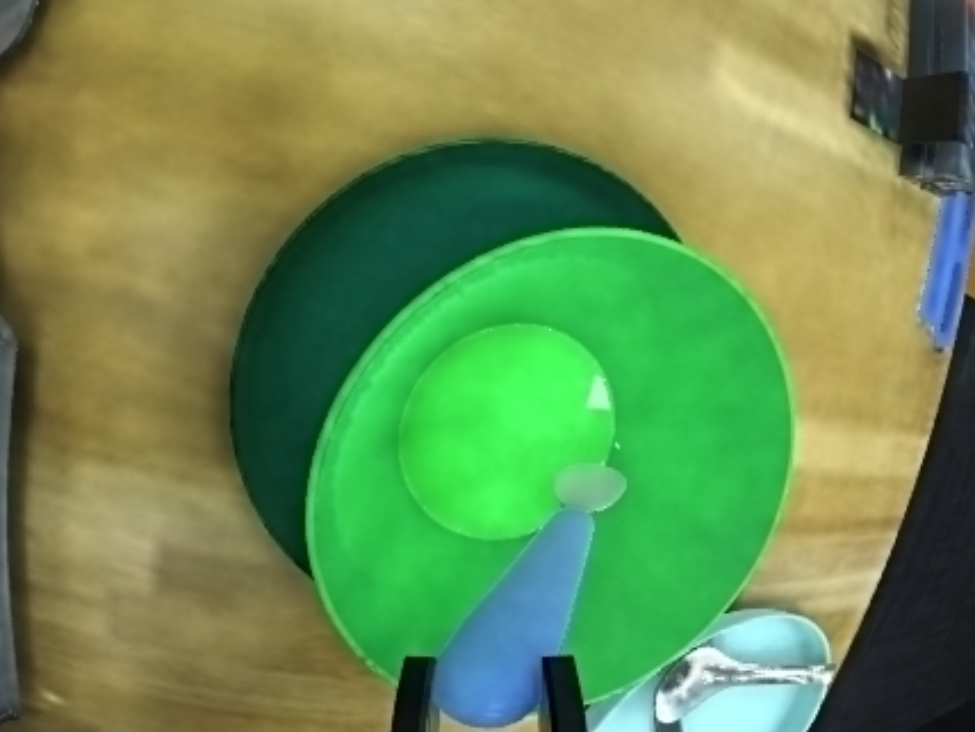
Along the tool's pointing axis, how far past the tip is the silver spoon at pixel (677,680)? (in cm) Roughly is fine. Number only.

14

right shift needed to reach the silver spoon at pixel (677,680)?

yes

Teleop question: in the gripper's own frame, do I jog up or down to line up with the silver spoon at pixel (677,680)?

down

